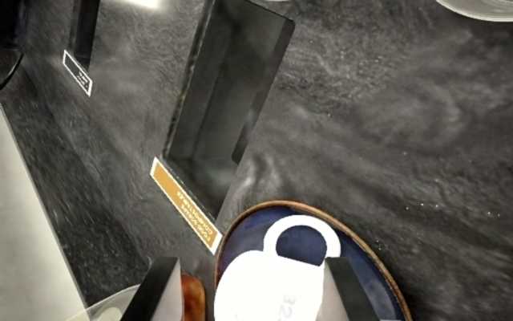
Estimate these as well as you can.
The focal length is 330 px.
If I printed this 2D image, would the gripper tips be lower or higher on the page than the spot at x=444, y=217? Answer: Lower
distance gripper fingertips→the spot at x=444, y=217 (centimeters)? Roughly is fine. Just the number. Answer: 18
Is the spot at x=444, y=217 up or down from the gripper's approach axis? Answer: down
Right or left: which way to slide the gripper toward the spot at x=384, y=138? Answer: right
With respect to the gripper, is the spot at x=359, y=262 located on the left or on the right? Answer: right
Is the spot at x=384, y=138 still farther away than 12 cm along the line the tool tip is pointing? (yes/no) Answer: Yes
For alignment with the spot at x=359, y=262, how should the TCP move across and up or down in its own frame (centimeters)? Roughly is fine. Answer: right by 9 and down by 8
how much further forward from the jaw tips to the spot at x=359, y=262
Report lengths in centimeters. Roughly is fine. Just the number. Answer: 15
